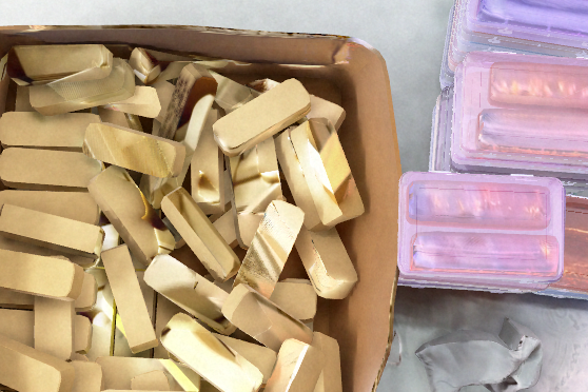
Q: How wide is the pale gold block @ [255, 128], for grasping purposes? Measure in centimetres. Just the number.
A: 5
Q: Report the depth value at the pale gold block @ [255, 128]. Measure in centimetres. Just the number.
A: 174
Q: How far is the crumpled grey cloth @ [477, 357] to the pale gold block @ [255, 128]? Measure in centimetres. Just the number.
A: 35
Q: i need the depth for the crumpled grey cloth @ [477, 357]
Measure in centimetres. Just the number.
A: 173
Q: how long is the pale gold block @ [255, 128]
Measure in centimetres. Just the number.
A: 11
